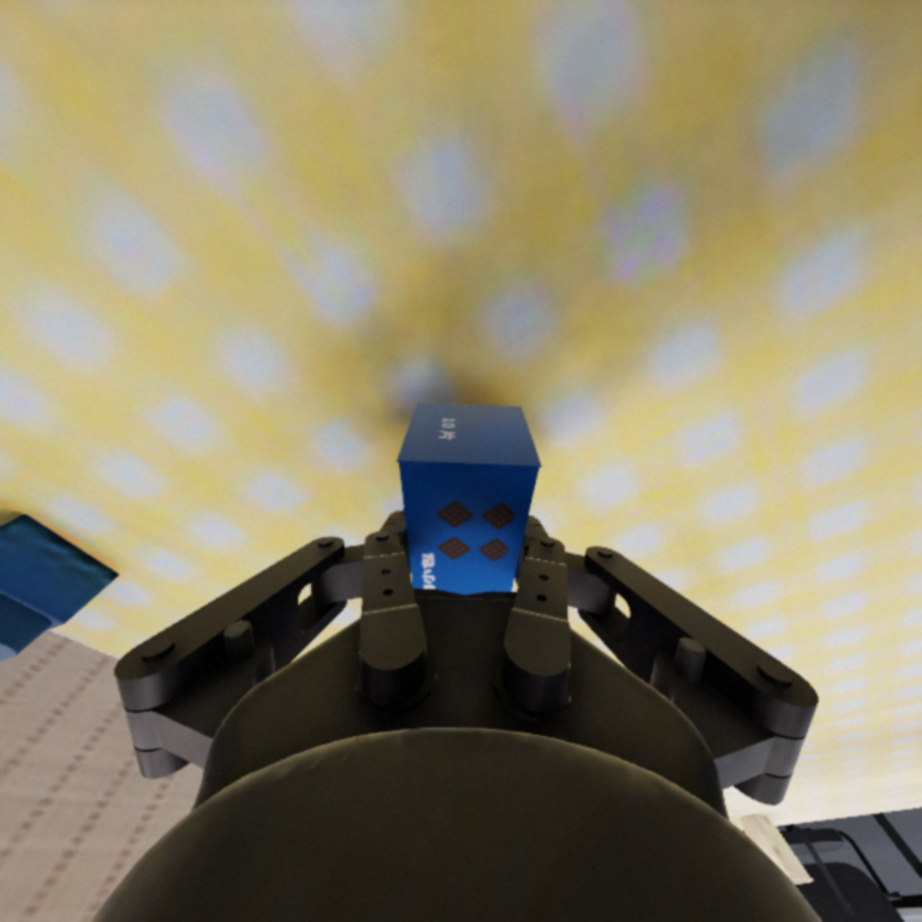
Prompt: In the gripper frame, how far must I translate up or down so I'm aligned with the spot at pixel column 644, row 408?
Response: 5.6 cm up

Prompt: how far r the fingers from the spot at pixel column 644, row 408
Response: 11.1 cm

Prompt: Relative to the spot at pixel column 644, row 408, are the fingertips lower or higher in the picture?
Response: lower

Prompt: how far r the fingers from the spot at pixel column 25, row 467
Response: 25.4 cm

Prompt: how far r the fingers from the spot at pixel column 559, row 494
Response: 7.0 cm

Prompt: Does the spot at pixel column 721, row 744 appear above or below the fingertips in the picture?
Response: below

